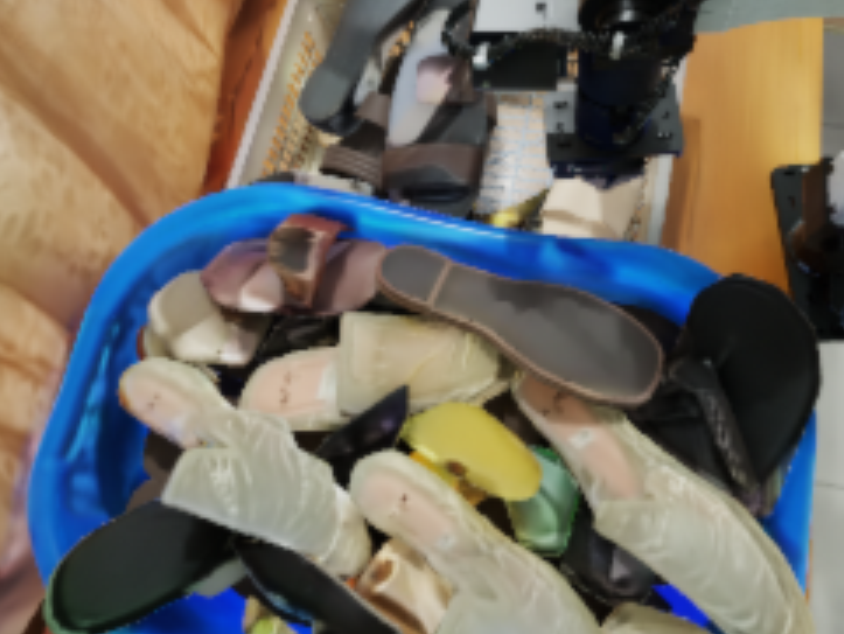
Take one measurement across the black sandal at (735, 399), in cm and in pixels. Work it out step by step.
Actual size ≈ 14.4 cm
Opposite edges: (690, 471), (795, 305)
Size in pixels = √((795 − 690)² + (471 − 305)²) = 196 px
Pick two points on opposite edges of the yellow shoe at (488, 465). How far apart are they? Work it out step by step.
Actual size ≈ 10.6 cm
Opposite edges: (420, 413), (531, 497)
Size in pixels = √((531 − 420)² + (497 − 413)²) = 139 px
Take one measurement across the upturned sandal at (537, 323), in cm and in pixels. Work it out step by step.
Actual size ≈ 24.5 cm
Opposite edges: (387, 248), (658, 384)
Size in pixels = √((658 − 387)² + (384 − 248)²) = 303 px
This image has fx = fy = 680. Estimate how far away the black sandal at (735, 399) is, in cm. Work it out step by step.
Distance from the camera = focal length × actual size / size in pixels = 680 × 14.4 / 196 = 50.0 cm
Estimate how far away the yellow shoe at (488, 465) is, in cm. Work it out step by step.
Distance from the camera = focal length × actual size / size in pixels = 680 × 10.6 / 139 = 51.9 cm
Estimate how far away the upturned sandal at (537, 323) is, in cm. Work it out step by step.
Distance from the camera = focal length × actual size / size in pixels = 680 × 24.5 / 303 = 55.0 cm
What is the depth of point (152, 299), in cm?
63.3
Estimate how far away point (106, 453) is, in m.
0.633
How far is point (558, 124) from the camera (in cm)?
54.0
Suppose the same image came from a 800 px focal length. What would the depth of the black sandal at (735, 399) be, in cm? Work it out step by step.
Distance from the camera = focal length × actual size / size in pixels = 800 × 14.4 / 196 = 58.8 cm
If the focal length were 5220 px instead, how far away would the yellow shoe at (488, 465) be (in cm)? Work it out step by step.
Distance from the camera = focal length × actual size / size in pixels = 5220 × 10.6 / 139 = 398.1 cm
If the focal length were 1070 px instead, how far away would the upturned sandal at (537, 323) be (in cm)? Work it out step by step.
Distance from the camera = focal length × actual size / size in pixels = 1070 × 24.5 / 303 = 86.5 cm
